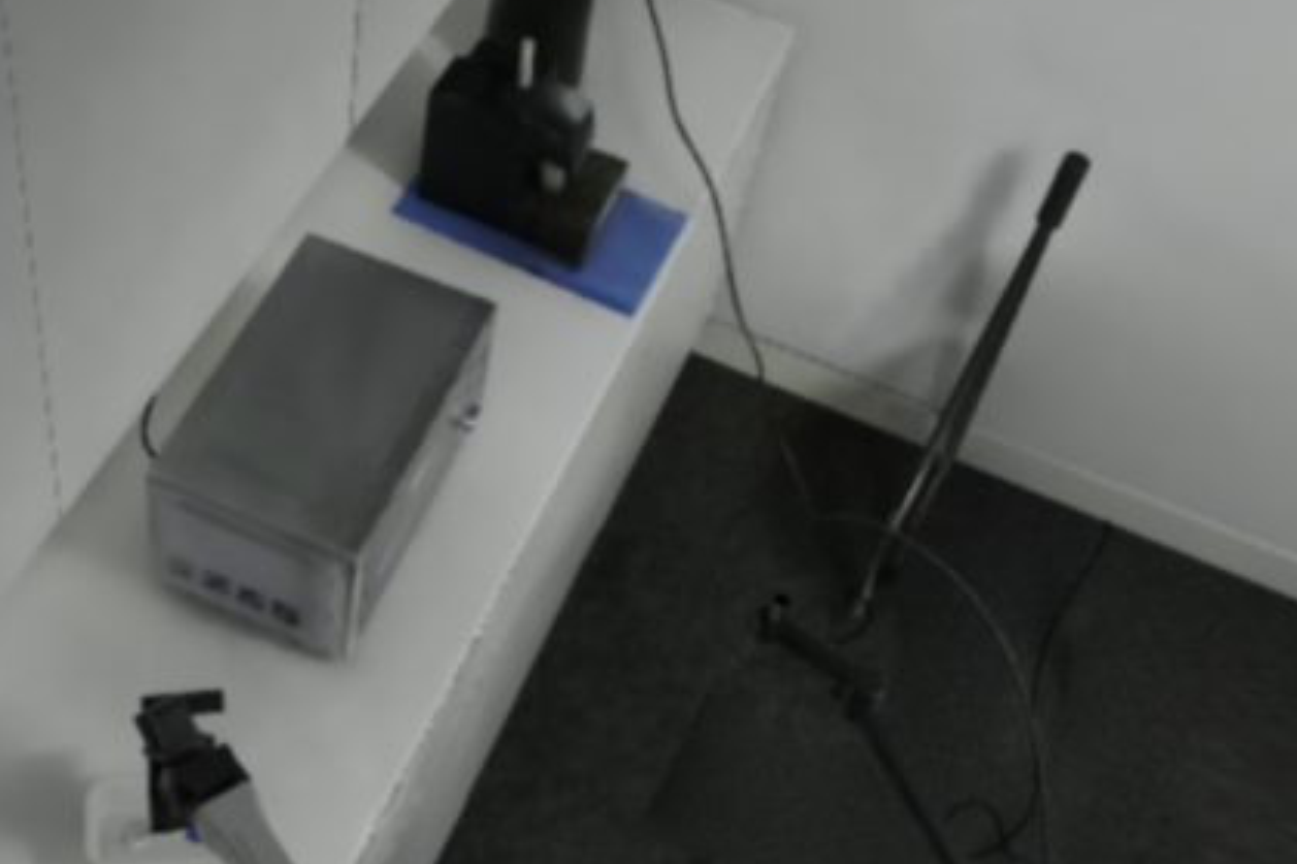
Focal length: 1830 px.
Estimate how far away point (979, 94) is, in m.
3.180
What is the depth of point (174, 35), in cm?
154.5
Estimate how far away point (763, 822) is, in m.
3.186
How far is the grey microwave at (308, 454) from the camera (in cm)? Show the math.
Real size ≈ 49.8 cm
Opposite edges: (223, 606), (411, 272)
Size in pixels = √((411 - 223)² + (606 - 272)²) = 383 px
Distance from the camera = focal length · real size / size in pixels = 1830 · 49.8 / 383 = 237.9 cm
